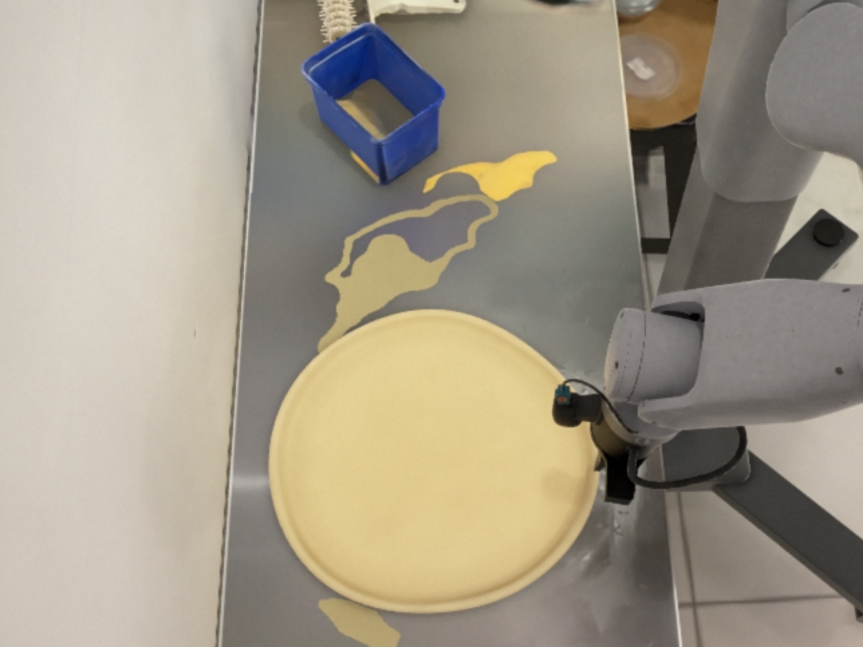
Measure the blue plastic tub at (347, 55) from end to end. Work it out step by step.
Actual span ≈ 16.8 cm
Opposite edges: (329, 45), (428, 155)
Span in the image = √((428 - 329)² + (155 - 45)²) = 148 px
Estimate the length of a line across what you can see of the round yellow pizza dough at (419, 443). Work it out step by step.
Actual span ≈ 33.7 cm
Opposite edges: (361, 326), (497, 600)
Span in the image = √((497 - 361)² + (600 - 326)²) = 306 px
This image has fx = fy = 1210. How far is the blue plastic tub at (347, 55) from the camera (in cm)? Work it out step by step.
Distance from the camera = focal length × actual span / span in the image = 1210 × 16.8 / 148 = 137.4 cm
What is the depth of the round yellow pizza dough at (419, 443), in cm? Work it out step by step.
Distance from the camera = focal length × actual span / span in the image = 1210 × 33.7 / 306 = 133.3 cm
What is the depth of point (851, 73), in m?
0.918
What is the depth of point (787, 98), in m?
0.972
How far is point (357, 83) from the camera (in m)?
1.454
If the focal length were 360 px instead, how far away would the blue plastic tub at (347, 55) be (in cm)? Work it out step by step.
Distance from the camera = focal length × actual span / span in the image = 360 × 16.8 / 148 = 40.9 cm
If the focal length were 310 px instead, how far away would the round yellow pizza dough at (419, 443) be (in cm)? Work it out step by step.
Distance from the camera = focal length × actual span / span in the image = 310 × 33.7 / 306 = 34.1 cm
